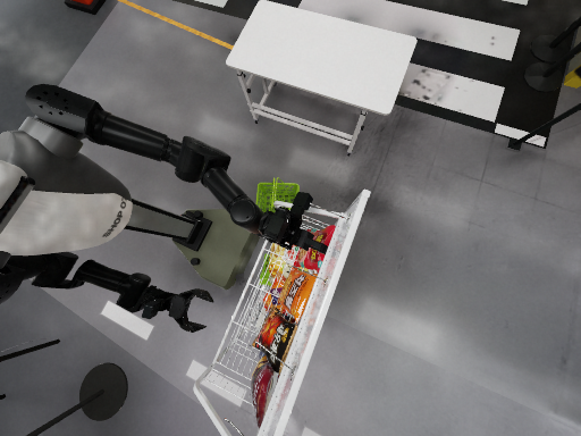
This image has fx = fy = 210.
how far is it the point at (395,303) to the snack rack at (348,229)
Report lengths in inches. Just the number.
62.4
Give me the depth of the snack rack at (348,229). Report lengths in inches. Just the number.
16.0
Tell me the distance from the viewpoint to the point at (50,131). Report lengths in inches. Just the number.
19.7
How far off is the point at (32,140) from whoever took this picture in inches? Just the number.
19.1
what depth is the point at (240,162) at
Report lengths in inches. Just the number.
80.2
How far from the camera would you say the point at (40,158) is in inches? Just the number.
19.1
